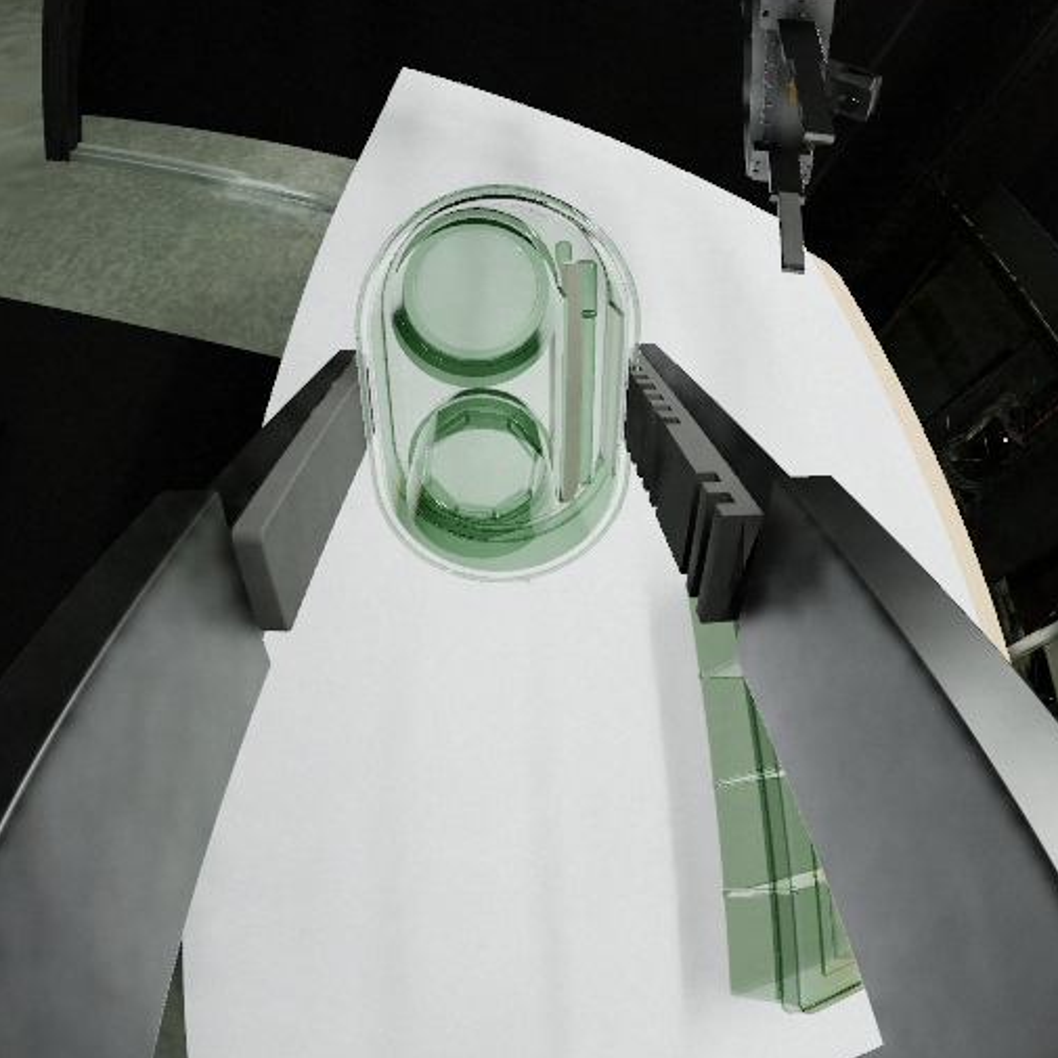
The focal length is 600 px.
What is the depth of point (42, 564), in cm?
40.3
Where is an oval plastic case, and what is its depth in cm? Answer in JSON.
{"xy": [457, 401], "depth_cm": 8.5}
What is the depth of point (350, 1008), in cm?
12.8
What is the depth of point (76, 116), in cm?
102.1
